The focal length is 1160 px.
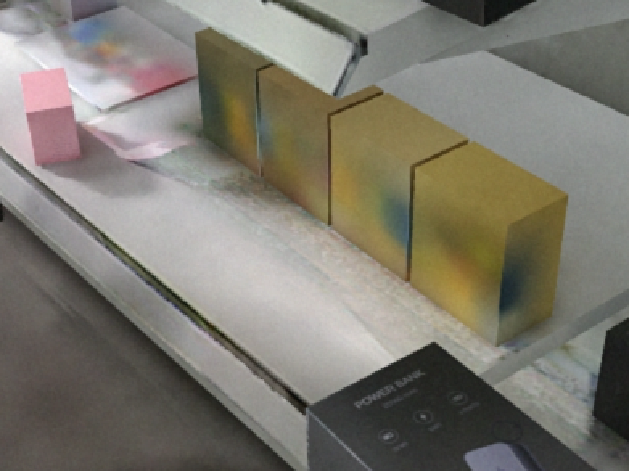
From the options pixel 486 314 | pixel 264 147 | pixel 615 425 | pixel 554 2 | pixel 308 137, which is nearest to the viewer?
pixel 554 2

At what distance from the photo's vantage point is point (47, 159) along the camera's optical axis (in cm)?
104.7

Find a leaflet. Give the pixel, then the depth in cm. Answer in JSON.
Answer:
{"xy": [131, 53], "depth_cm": 121.3}

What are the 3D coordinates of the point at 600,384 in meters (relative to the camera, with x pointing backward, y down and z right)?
(-0.762, 0.096, 0.184)

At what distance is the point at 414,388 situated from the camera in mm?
703

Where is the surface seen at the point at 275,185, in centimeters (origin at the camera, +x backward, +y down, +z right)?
(-100.7, -4.3, -3.3)

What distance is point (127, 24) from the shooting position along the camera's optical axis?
126.9 cm

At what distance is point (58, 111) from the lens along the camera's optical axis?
102.3cm

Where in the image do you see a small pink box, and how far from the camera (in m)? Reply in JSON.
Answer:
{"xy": [49, 145], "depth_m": 1.039}

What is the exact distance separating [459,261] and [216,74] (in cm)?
30.7

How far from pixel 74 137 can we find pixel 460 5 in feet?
1.758

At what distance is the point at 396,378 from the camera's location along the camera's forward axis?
0.710 metres

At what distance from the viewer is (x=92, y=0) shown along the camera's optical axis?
1290 millimetres

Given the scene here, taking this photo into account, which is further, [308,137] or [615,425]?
[308,137]

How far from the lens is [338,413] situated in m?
0.686

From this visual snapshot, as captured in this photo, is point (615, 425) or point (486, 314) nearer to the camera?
point (615, 425)

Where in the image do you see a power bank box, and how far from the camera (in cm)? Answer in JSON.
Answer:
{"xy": [459, 450], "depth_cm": 66.1}

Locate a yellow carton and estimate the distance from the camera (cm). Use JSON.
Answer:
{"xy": [505, 237], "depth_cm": 78.3}

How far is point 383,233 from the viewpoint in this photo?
35.42 inches

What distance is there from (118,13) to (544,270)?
0.659 meters

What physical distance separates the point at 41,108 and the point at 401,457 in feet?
1.712
